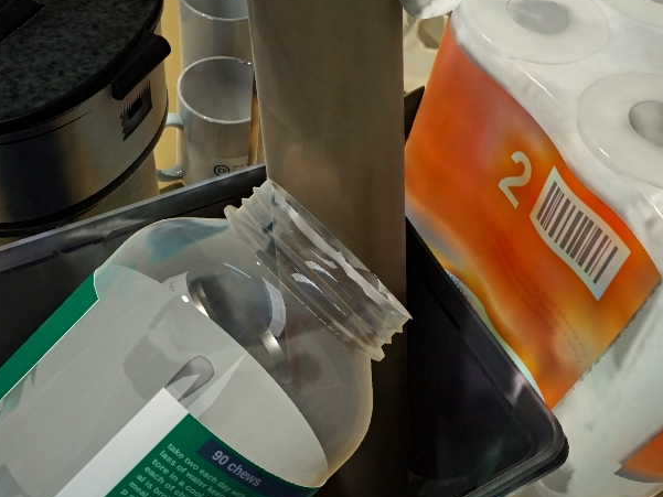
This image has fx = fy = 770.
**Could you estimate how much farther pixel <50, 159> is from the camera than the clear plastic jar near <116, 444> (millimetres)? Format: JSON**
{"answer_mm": 190}

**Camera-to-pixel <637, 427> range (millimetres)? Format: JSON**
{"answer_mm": 443}

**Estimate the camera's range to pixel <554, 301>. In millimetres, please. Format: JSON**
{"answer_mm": 488}

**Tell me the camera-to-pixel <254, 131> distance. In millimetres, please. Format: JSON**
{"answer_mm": 502}

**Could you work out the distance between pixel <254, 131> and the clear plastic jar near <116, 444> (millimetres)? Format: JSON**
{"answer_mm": 359}

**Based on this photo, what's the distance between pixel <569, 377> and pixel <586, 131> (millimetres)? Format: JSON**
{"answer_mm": 163}

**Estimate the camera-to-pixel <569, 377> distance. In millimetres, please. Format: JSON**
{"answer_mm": 492}

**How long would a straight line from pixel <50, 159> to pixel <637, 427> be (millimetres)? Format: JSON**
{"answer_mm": 350}

